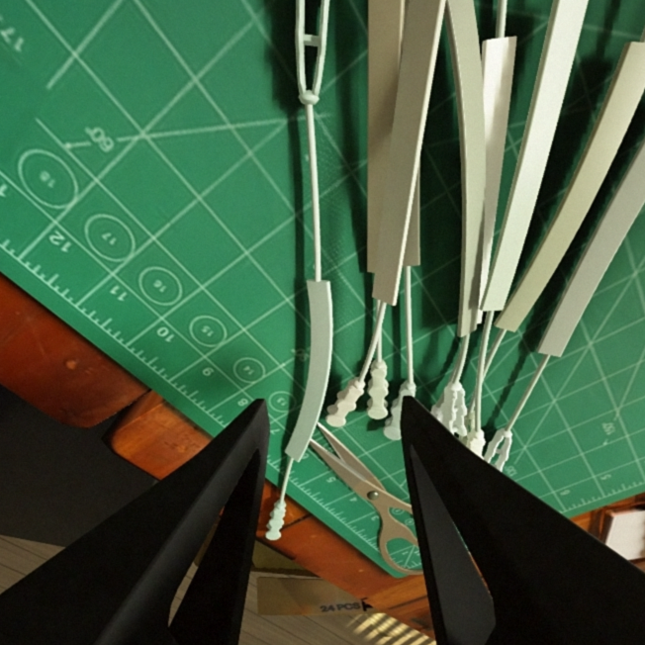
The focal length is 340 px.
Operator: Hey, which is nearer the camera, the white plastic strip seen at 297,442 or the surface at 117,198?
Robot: the surface at 117,198
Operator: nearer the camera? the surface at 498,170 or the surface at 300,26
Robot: the surface at 300,26
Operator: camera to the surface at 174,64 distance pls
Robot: 10.8 centimetres
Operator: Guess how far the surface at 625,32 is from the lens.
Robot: 9.9 centimetres
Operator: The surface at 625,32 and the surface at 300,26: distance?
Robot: 9.9 centimetres
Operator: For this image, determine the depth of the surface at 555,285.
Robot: 14.0 centimetres
